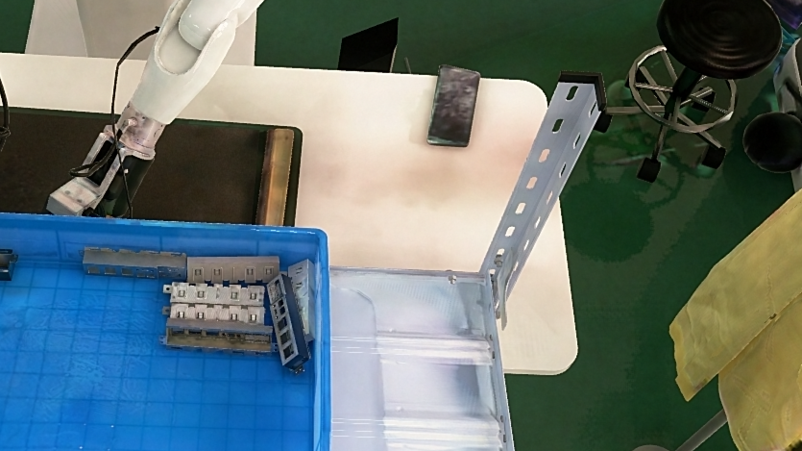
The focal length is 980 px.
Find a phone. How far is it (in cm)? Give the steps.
Pixel: (452, 112)
Endpoints: (433, 104), (474, 111)
Apparent size = √((474 - 433)² + (111 - 104)²) = 42 px
Actual size ≈ 7.5 cm
Distance from the camera = focal length × actual size / apparent size = 980 × 7.5 / 42 = 175.0 cm
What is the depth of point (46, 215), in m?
1.183
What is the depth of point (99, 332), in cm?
117.4
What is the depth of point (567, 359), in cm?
155.3
